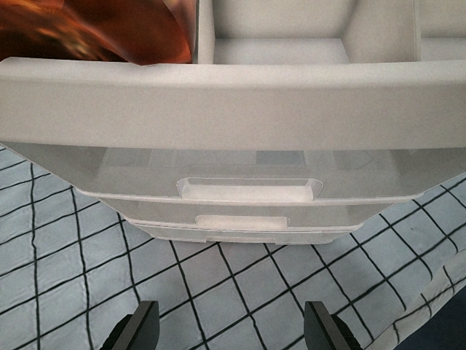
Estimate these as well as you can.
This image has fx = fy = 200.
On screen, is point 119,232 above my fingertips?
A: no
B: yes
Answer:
B
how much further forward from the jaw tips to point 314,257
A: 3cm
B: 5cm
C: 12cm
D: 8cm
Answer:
C
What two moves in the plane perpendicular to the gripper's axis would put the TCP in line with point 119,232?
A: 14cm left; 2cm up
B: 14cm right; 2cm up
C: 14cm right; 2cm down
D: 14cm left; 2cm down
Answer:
D
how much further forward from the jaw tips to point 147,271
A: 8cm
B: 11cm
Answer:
B
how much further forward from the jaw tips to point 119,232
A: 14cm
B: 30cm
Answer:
A
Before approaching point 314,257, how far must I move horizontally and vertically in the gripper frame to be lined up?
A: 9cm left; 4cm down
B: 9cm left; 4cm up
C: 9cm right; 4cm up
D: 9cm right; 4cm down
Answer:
D
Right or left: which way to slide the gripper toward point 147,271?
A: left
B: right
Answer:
A
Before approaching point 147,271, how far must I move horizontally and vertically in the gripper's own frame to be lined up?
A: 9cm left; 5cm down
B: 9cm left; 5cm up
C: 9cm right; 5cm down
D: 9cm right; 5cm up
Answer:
A
